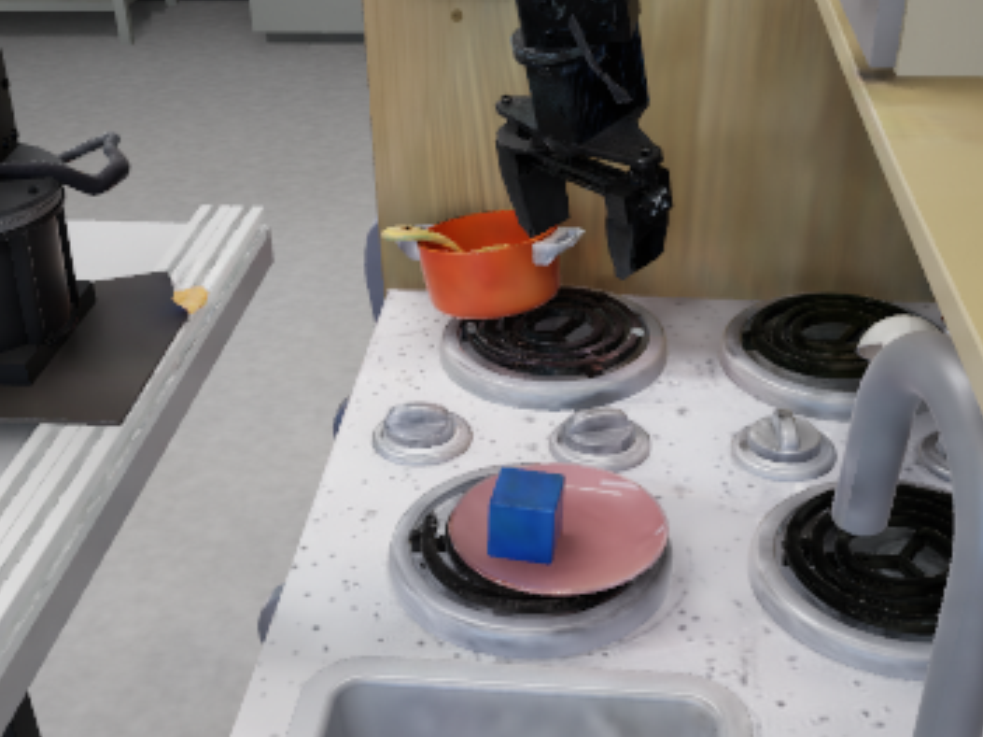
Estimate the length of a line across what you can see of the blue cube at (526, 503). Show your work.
Real size ≈ 4.0 cm
Opposite edges: (518, 559), (531, 471)
Size in pixels = sqrt((531 - 518)^2 + (559 - 471)^2) = 89 px
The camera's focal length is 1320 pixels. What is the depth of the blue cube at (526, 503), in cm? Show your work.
Depth = focal length * real size / size in pixels = 1320 * 4.0 / 89 = 59.3 cm
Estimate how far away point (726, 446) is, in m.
0.70
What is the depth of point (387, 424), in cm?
70.2
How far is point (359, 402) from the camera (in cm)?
74.5
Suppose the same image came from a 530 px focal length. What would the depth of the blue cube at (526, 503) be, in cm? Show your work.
Depth = focal length * real size / size in pixels = 530 * 4.0 / 89 = 23.8 cm
